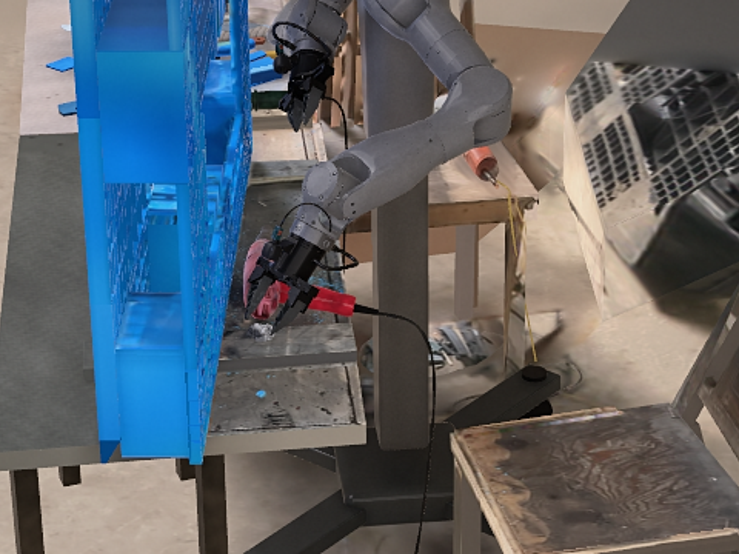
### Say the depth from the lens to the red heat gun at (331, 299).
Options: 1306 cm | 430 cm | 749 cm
430 cm

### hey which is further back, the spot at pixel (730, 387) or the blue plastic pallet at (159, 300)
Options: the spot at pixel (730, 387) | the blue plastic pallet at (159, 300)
the spot at pixel (730, 387)

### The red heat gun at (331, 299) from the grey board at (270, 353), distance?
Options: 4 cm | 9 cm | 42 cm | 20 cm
20 cm

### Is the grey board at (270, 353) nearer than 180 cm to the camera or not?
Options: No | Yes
No

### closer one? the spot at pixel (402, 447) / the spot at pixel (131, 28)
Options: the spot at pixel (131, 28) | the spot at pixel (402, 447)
the spot at pixel (131, 28)

